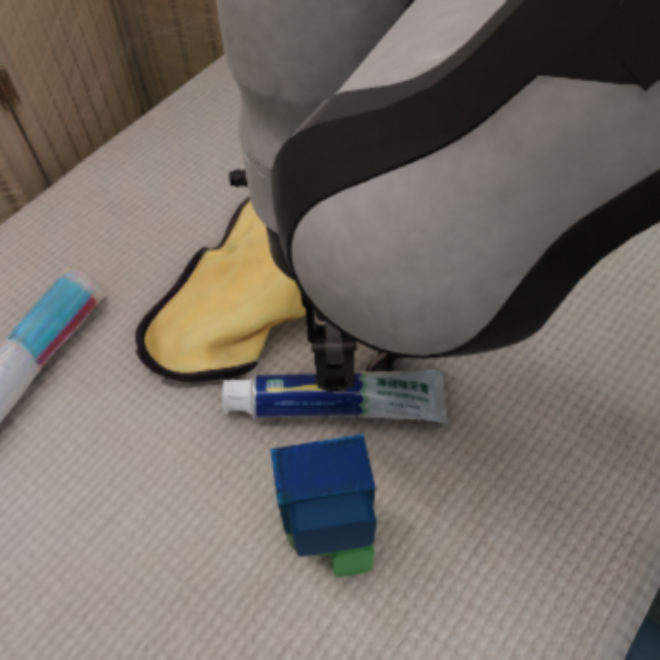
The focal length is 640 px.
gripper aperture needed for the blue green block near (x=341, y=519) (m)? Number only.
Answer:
0.062
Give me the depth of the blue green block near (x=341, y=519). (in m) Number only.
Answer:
0.398
